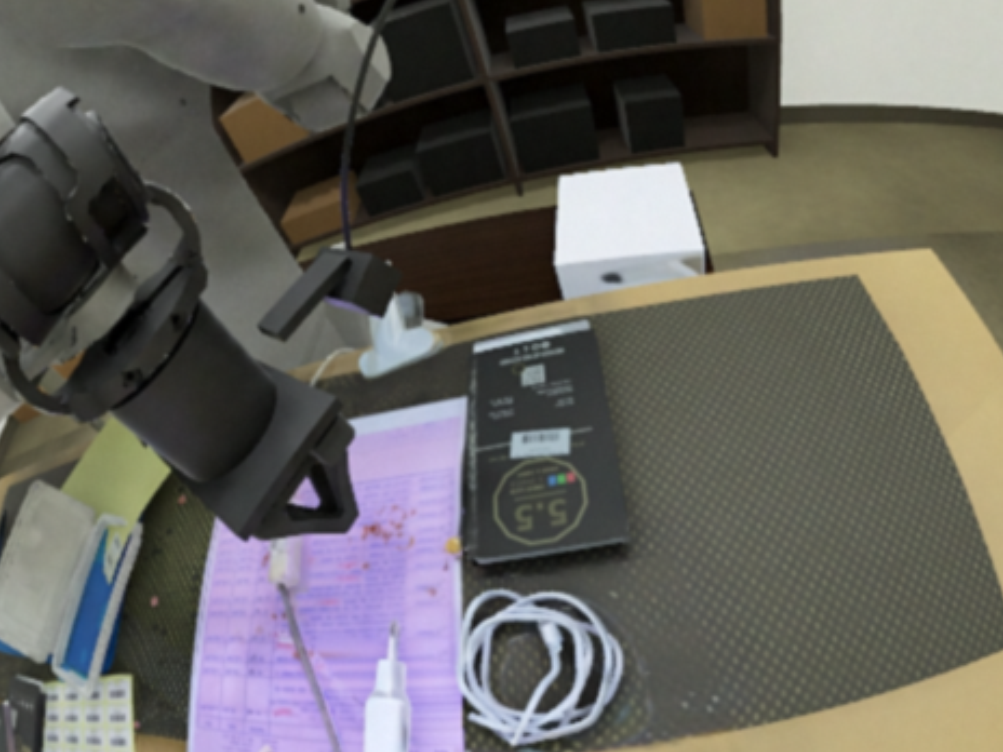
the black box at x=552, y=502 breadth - 9 cm
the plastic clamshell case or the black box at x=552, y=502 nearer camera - the black box
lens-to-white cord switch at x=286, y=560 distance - 33 cm
